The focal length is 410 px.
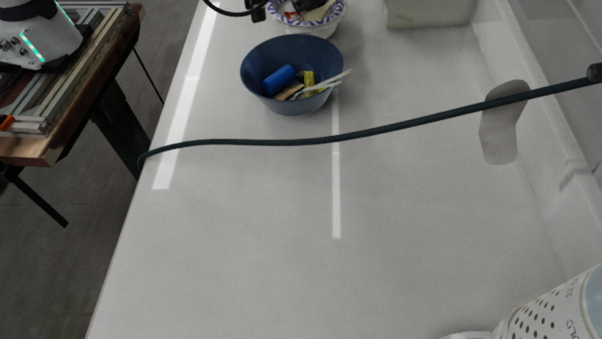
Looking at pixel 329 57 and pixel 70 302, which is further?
pixel 70 302

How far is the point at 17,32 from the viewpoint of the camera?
3.082ft

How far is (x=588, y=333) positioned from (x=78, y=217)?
183.5 cm

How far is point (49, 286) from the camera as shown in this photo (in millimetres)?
1514

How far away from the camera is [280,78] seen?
73.3 centimetres

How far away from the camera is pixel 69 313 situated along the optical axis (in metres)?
1.44

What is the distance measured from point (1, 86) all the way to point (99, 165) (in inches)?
33.18

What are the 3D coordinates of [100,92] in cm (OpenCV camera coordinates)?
(-53.9, -20.6, 110.7)

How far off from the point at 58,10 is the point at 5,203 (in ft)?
3.86

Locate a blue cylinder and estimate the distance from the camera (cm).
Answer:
(270, 84), 72.5 cm

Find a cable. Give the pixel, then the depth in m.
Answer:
(563, 88), 0.379 m

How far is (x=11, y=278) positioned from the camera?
1.55 m

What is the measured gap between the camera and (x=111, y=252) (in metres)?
1.58

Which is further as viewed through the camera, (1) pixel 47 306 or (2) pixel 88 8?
(1) pixel 47 306

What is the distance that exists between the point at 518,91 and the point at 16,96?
3.724ft

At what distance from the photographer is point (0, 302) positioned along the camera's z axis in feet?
4.91

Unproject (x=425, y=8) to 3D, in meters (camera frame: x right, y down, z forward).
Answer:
(0.241, -0.312, 0.797)

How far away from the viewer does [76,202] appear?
1.74m

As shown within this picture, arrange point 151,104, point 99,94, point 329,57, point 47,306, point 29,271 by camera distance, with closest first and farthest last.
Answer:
point 329,57, point 99,94, point 47,306, point 29,271, point 151,104
